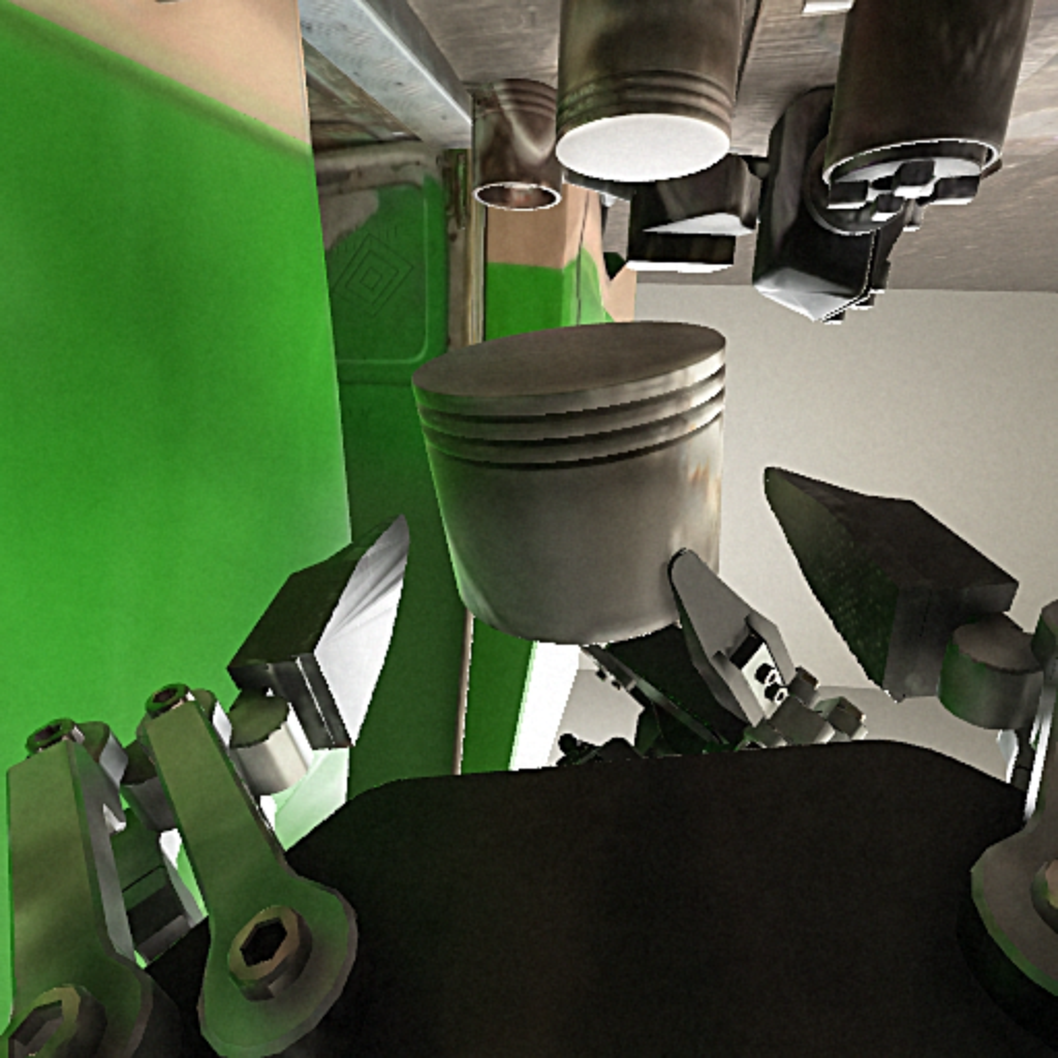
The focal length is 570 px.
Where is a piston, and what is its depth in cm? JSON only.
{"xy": [583, 418], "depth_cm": 11.1}
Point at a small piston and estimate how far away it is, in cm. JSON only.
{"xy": [513, 125], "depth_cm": 32.1}
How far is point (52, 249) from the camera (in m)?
0.14
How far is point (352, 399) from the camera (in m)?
0.85
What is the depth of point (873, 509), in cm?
9.7
